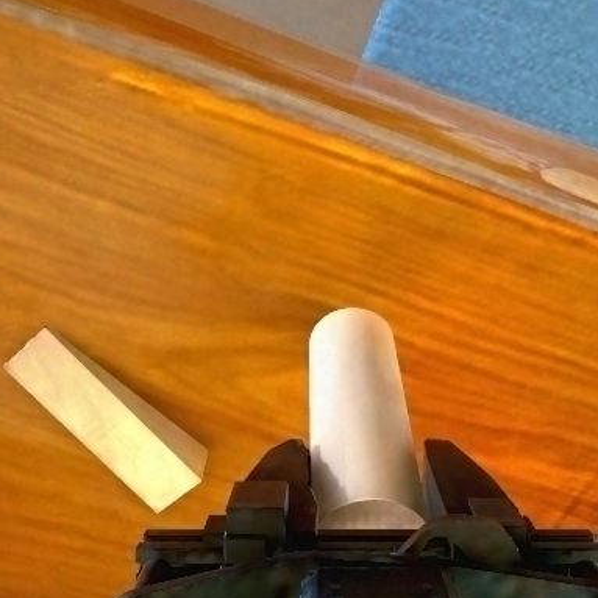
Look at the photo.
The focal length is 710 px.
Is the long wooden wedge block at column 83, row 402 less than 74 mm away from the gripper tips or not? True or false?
False
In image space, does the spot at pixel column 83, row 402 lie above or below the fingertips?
Above
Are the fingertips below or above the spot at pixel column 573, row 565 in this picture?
Above
